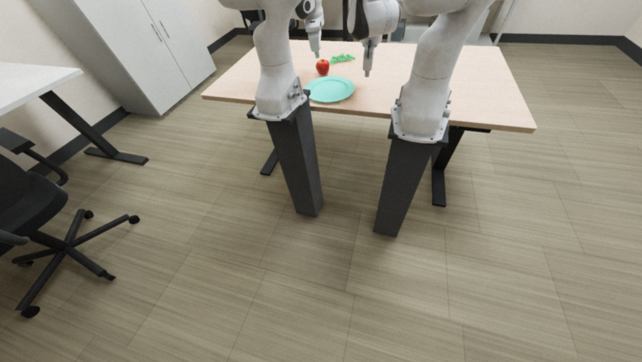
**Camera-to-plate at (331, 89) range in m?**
Somewhere near 1.08 m.

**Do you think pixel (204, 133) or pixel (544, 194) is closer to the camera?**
Looks like pixel (544, 194).

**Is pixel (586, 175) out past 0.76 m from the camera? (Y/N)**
Y

